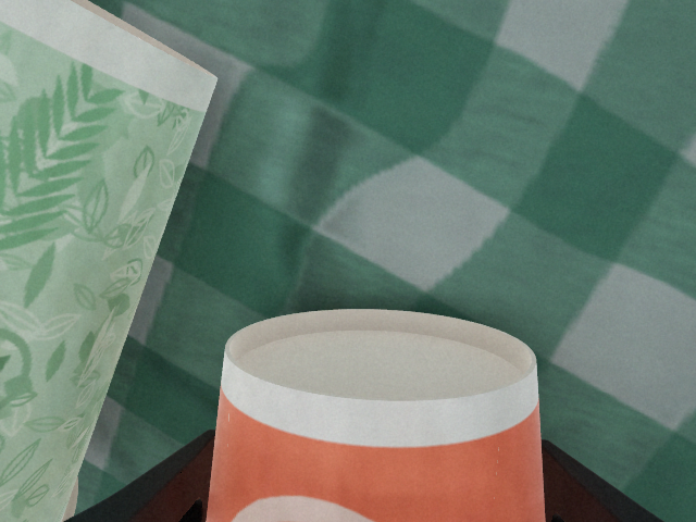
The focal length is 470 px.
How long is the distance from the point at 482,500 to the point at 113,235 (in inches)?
3.19

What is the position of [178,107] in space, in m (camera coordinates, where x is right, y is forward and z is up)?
(-0.033, 0.092, 0.030)

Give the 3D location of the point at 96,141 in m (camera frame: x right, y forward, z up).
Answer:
(-0.044, 0.082, 0.021)

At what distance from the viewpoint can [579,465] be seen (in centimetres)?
8.8

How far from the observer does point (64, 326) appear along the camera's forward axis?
94 mm

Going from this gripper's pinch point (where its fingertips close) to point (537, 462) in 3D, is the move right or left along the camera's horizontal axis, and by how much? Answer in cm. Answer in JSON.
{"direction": "right", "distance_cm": 2.6}

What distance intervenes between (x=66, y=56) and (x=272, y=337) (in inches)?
2.66

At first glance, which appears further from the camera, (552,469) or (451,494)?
(552,469)

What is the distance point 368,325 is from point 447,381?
0.125 ft

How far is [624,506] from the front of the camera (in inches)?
2.90

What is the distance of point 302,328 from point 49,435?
6.1 centimetres

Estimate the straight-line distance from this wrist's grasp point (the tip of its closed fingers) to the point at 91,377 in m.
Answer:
0.068

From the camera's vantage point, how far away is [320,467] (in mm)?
65

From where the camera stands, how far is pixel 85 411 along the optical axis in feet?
0.373

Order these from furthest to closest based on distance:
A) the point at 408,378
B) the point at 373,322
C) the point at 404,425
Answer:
1. the point at 373,322
2. the point at 408,378
3. the point at 404,425

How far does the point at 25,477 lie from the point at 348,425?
0.284ft

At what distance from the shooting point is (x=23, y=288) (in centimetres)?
8.4

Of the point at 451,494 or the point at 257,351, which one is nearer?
the point at 451,494

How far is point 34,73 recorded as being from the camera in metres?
0.073

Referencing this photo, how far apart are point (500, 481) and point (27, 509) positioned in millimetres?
110

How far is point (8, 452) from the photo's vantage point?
3.83 inches

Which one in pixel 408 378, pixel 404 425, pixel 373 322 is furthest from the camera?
pixel 373 322

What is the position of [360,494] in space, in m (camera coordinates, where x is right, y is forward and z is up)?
(0.002, 0.064, -0.032)

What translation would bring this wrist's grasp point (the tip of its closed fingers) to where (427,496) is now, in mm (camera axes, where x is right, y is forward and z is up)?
(5, -44, 13)

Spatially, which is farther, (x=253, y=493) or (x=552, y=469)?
(x=552, y=469)

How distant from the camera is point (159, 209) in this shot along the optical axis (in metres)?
0.103
